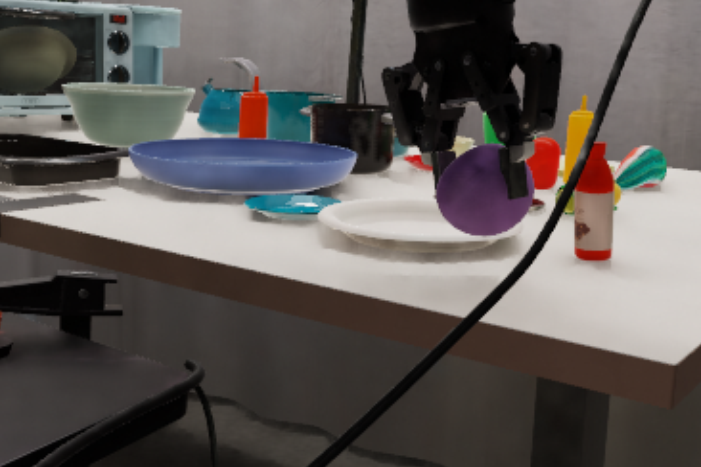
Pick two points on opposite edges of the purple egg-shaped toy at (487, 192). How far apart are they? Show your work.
Physical span ≈ 6.4 cm
Edge pixels: (454, 159), (518, 223)
Apparent span = √((518 - 454)² + (223 - 159)²) = 91 px
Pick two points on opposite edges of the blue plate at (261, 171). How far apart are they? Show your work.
Physical span ≈ 22.3 cm
Edge pixels: (136, 166), (351, 166)
Apparent span = 351 - 136 = 215 px
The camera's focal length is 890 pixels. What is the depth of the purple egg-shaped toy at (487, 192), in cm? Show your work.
Depth = focal length × physical span / apparent span = 890 × 6.4 / 91 = 62.6 cm
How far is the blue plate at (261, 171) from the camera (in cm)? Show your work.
Depth = focal length × physical span / apparent span = 890 × 22.3 / 215 = 92.3 cm
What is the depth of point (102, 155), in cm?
94.6
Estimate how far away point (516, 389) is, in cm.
185.7
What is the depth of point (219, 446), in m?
2.065
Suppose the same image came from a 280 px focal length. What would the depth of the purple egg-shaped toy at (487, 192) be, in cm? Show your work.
Depth = focal length × physical span / apparent span = 280 × 6.4 / 91 = 19.7 cm
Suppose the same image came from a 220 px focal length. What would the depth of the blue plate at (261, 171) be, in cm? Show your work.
Depth = focal length × physical span / apparent span = 220 × 22.3 / 215 = 22.8 cm
